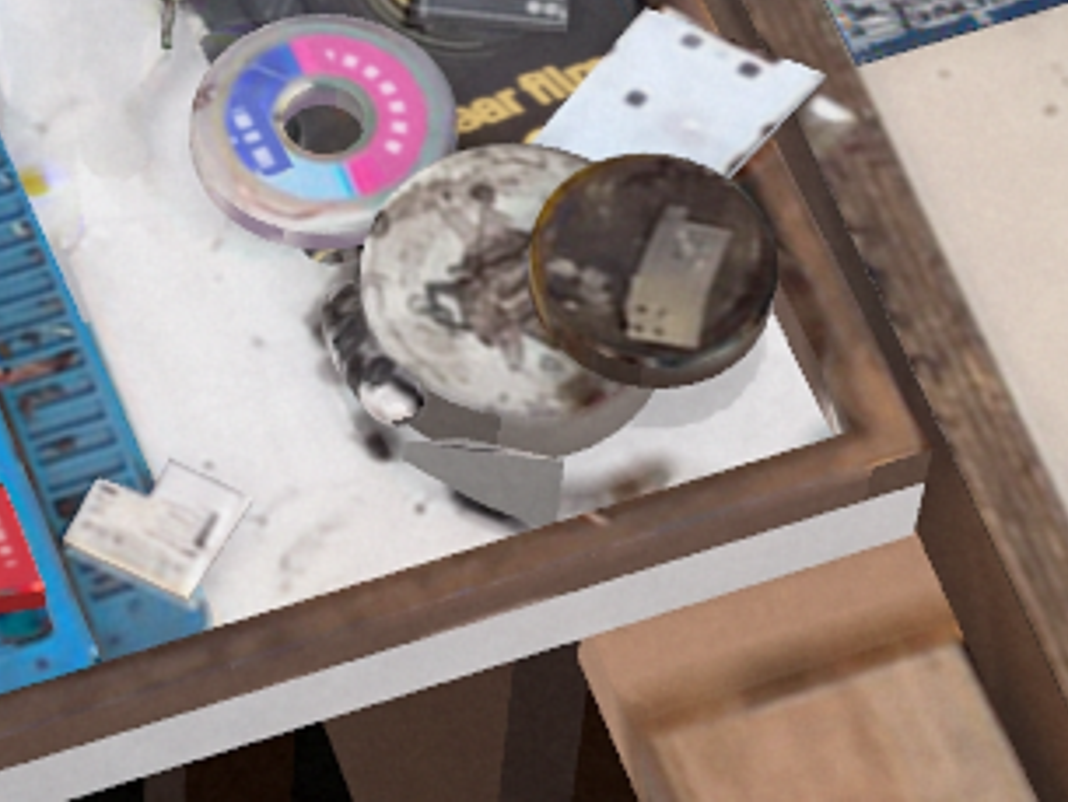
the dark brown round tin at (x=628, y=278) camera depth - 1.21 meters
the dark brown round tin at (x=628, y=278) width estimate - 0.05 meters
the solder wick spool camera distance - 1.25 meters
